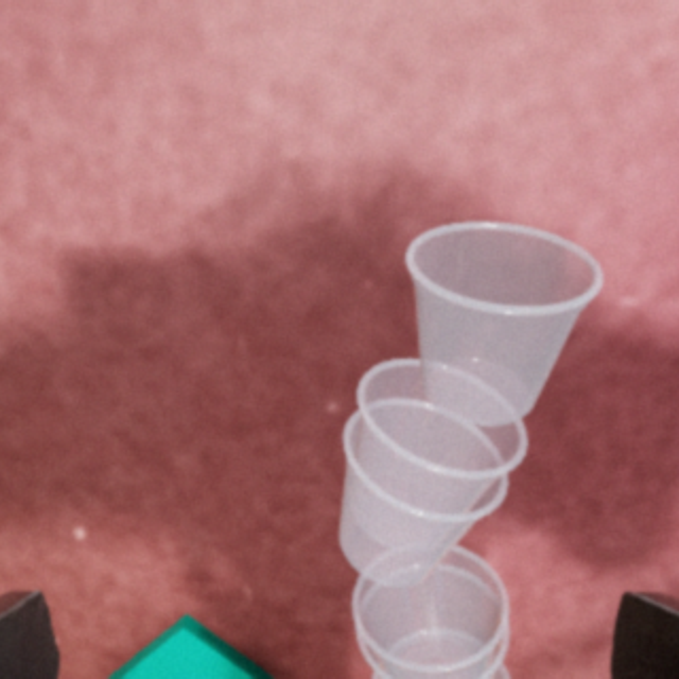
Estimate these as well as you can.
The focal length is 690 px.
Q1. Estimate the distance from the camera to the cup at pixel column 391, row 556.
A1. 168 millimetres

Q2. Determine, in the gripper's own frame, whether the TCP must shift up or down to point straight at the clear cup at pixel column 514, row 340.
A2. up

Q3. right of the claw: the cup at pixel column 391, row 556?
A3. yes

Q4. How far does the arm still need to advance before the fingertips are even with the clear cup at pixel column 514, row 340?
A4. 58 millimetres

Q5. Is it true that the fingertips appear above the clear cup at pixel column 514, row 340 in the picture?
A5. no

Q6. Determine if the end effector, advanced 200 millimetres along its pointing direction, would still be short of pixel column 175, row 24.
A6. no

